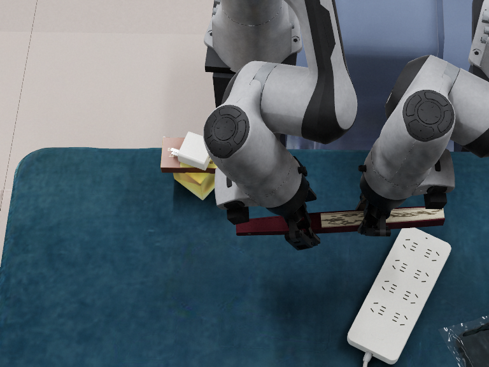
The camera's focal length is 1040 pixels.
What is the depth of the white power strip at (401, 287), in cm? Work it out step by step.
True size: about 24.9 cm
Endpoints: (365, 361), (428, 233)
Size in pixels = sqrt((428 - 365)^2 + (361 - 233)^2) = 143 px
Depth = focal length * true size / size in pixels = 1040 * 24.9 / 143 = 181.1 cm
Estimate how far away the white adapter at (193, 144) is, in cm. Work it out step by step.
True size: about 5.4 cm
Endpoints: (187, 164), (197, 134)
Size in pixels = sqrt((197 - 187)^2 + (164 - 134)^2) = 32 px
Depth = focal length * true size / size in pixels = 1040 * 5.4 / 32 = 175.5 cm
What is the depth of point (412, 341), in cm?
172.0
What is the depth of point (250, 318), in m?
1.75
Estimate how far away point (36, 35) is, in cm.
282.5
